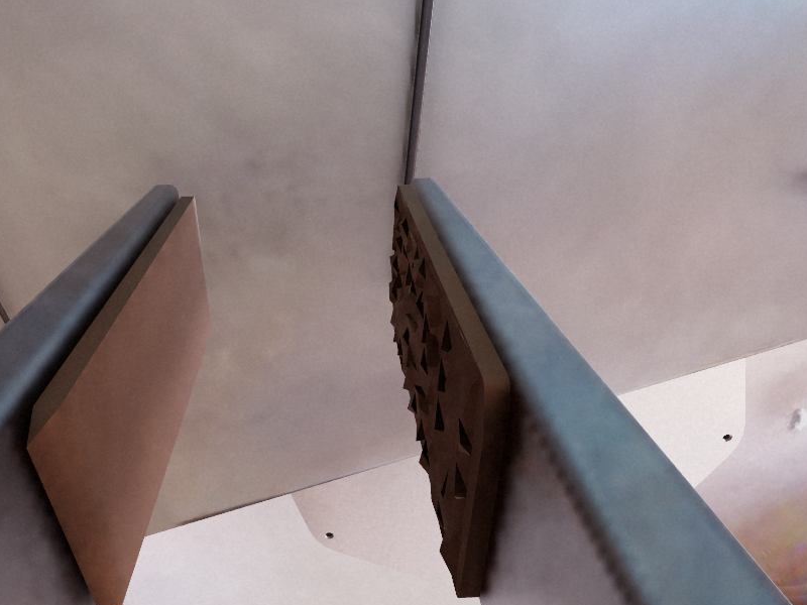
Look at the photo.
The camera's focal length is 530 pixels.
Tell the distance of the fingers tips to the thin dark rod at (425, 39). roughly 7.7 centimetres
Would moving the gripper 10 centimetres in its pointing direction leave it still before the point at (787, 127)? no
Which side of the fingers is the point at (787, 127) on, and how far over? Estimate: 13.5 centimetres to the right.
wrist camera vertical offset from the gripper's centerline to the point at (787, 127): A correction of 0.7 centimetres up.
